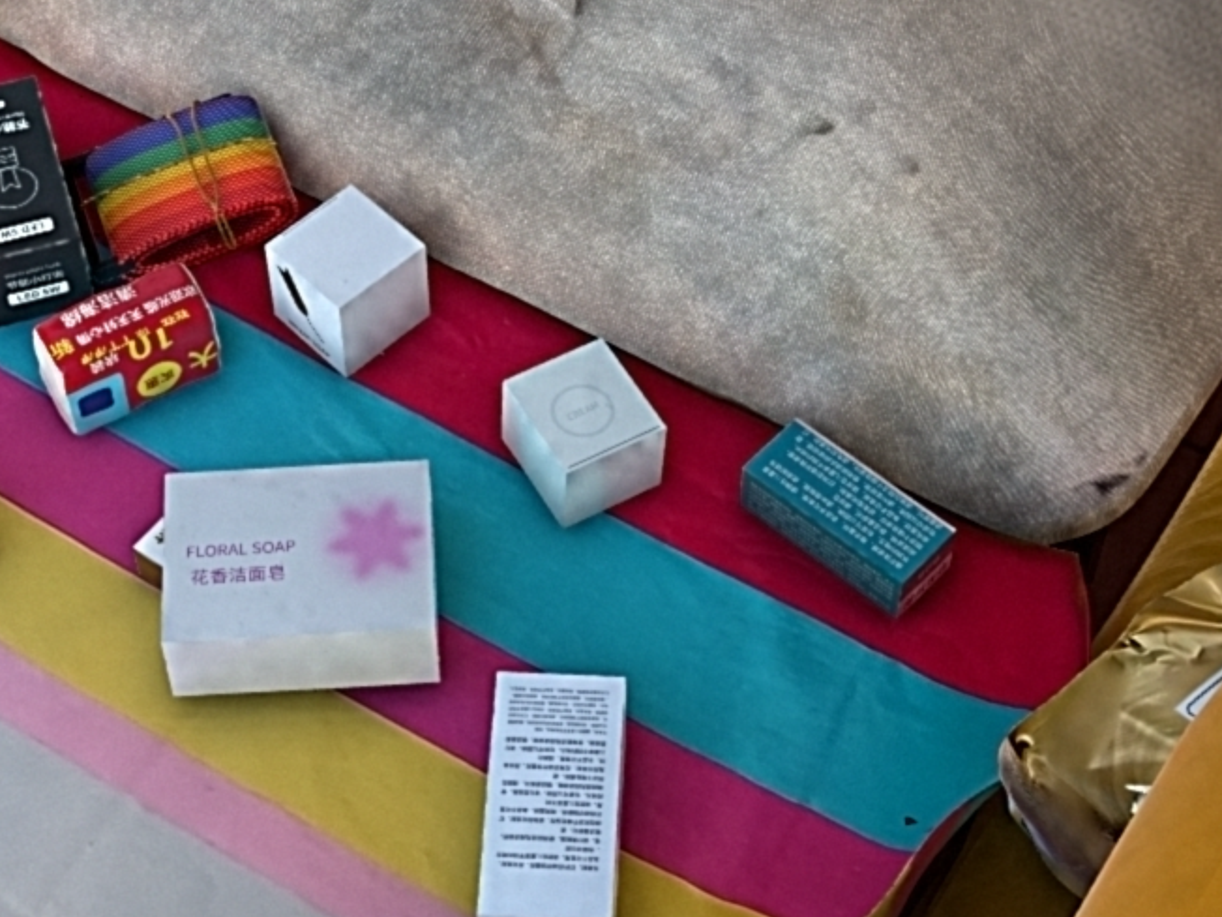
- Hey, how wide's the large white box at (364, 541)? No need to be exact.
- I'd estimate 9 cm.
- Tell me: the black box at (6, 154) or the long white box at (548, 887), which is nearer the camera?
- The long white box is closest.
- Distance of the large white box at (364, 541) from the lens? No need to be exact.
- It's roughly 90 cm from the lens.
